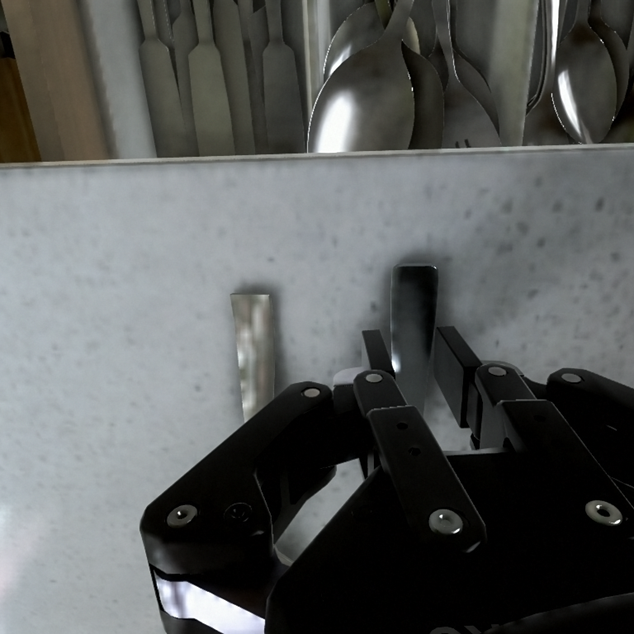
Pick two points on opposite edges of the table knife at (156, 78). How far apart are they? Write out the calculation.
Real span ≈ 2.0 cm
Endpoints: (143, 81), (174, 76)
Span in the image = √((174 - 143)² + (81 - 76)²) = 31 px
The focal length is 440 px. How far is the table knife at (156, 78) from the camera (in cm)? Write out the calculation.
Depth = focal length × real span / span in the image = 440 × 2.0 / 31 = 28.4 cm
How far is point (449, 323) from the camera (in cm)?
17.8
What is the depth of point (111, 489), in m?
0.21
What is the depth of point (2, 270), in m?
0.17
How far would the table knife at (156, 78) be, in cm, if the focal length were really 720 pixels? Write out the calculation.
Depth = focal length × real span / span in the image = 720 × 2.0 / 31 = 46.5 cm
